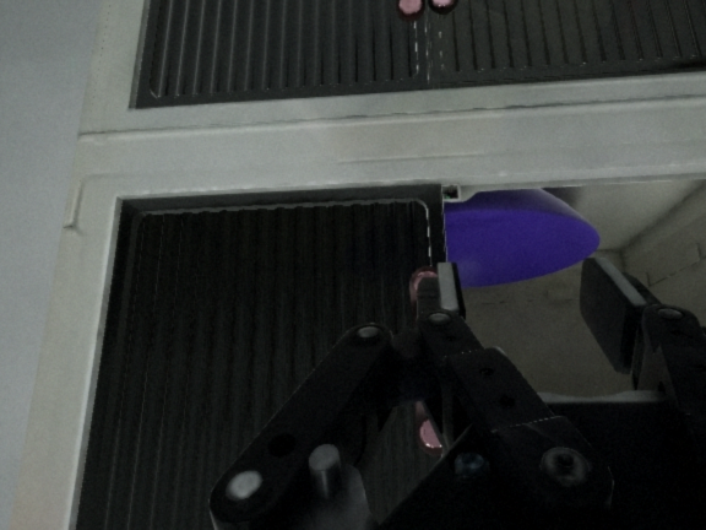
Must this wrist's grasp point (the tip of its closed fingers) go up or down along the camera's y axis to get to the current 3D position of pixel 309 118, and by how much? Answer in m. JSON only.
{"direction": "up", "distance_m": 0.099}

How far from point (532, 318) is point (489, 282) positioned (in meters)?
0.102

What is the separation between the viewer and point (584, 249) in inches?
14.24

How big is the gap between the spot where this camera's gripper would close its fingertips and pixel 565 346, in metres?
0.395

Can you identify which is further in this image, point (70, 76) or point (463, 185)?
point (70, 76)

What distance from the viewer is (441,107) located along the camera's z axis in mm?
285

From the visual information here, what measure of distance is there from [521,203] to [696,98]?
4.74 inches

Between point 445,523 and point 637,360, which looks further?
point 637,360

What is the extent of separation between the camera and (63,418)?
0.870 feet

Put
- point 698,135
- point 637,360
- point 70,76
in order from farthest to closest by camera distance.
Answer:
point 70,76, point 698,135, point 637,360

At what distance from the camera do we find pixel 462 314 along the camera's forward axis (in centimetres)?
12.6

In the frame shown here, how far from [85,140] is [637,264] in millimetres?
513

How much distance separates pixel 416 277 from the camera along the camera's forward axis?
0.255 metres

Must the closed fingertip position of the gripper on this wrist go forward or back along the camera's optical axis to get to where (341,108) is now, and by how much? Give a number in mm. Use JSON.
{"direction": "forward", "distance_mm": 134}

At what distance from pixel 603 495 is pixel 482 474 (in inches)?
0.82

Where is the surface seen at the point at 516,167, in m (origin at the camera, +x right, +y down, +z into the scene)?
(0.097, -0.057, 0.267)

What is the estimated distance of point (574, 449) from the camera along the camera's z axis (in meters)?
0.066

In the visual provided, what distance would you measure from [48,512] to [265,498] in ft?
0.796

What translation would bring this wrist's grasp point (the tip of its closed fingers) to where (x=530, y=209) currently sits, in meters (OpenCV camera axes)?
(0.051, -0.041, 0.115)

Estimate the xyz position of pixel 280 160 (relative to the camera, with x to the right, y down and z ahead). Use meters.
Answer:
(-0.043, -0.064, 0.291)

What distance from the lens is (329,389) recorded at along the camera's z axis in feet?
0.319

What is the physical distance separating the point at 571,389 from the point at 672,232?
0.193m

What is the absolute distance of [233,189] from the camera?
0.291 m

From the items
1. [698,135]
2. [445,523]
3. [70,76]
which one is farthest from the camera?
[70,76]

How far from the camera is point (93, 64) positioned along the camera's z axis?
33.2 cm

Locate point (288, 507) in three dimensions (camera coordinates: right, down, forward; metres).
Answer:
(-0.010, 0.039, 0.076)

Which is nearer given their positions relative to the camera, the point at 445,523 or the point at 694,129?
the point at 445,523
